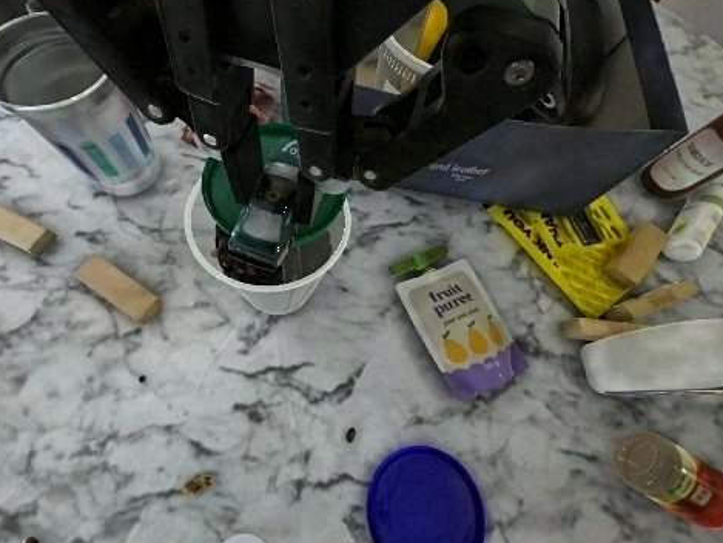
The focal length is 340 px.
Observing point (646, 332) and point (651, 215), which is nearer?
point (646, 332)

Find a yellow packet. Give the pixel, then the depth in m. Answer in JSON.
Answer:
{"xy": [608, 235], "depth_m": 0.394}

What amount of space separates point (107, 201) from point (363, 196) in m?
0.259

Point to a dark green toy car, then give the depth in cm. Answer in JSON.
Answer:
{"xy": [267, 244], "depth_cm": 14.1}

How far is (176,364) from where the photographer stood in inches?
10.42

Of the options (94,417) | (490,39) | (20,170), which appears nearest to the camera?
(490,39)

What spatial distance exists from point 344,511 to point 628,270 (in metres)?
0.335

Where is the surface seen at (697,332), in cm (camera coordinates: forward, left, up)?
(24.5, -20.6, -3.8)

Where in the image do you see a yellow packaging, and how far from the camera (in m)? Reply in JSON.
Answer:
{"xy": [535, 244], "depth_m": 0.369}

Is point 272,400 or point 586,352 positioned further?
point 586,352

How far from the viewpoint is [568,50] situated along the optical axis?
1.206 ft

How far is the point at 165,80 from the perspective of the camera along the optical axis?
0.102 meters

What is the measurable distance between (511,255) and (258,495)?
31.4 centimetres

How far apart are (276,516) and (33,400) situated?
0.695 ft

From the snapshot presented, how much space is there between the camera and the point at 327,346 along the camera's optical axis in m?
0.296

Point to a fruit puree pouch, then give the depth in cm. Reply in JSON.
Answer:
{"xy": [447, 300], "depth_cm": 31.0}

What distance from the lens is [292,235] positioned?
0.488 feet

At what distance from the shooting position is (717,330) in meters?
0.240

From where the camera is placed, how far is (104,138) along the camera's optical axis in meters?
0.241

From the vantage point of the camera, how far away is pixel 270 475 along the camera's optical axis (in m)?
0.251

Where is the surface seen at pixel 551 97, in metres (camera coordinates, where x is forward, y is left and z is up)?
(0.425, -0.211, 0.199)
